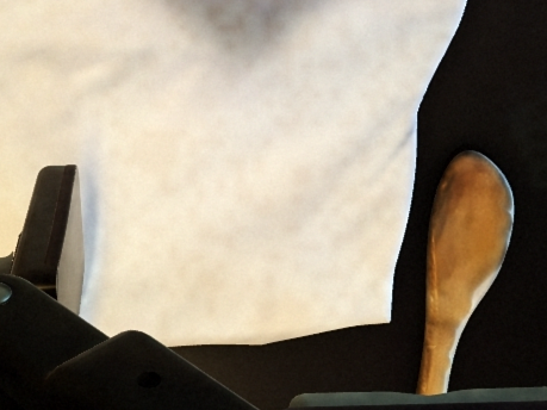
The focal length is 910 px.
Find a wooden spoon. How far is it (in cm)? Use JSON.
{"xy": [455, 237], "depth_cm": 41.5}
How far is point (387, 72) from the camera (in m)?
0.380
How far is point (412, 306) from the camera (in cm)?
43.2
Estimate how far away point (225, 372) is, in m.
0.426
